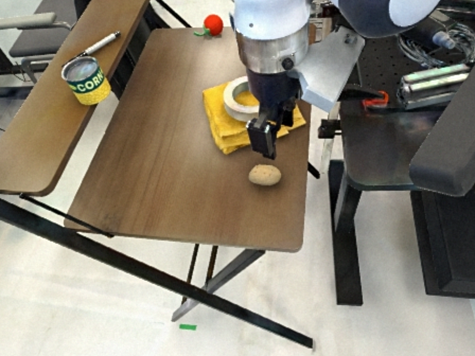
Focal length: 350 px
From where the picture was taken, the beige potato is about six hundred twenty millimetres away.
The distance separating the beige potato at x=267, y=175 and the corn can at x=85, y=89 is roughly three hundred fifty-three millimetres.
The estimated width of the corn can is sixty-one millimetres.
